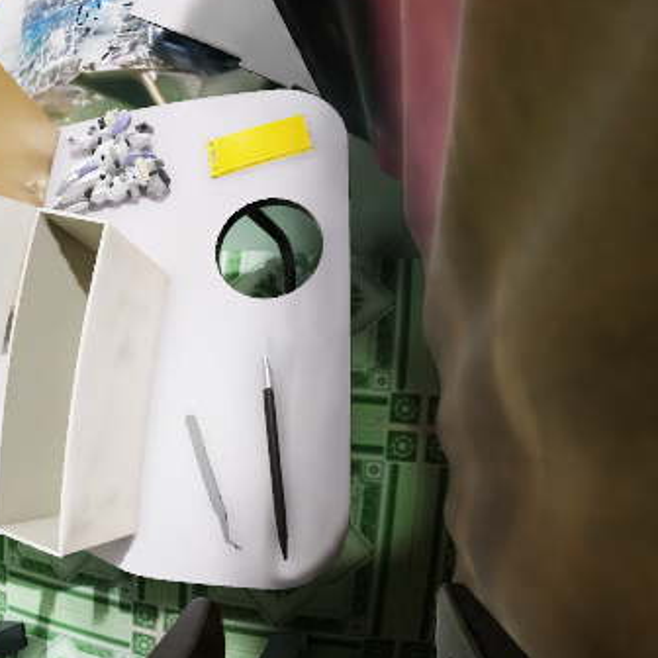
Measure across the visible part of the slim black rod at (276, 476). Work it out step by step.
Actual span ~ 15.8 cm
Opposite edges: (263, 337), (284, 559)
Apparent span = sqrt((284 - 263)**2 + (559 - 337)**2) = 223 px
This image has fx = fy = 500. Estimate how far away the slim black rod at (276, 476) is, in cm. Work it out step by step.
Distance from the camera = focal length * actual span / apparent span = 500 * 15.8 / 223 = 35.4 cm
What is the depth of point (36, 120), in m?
0.365
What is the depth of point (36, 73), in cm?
54.9
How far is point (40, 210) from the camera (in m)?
0.279
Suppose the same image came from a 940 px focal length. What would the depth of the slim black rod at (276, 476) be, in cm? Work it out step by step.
Distance from the camera = focal length * actual span / apparent span = 940 * 15.8 / 223 = 66.6 cm
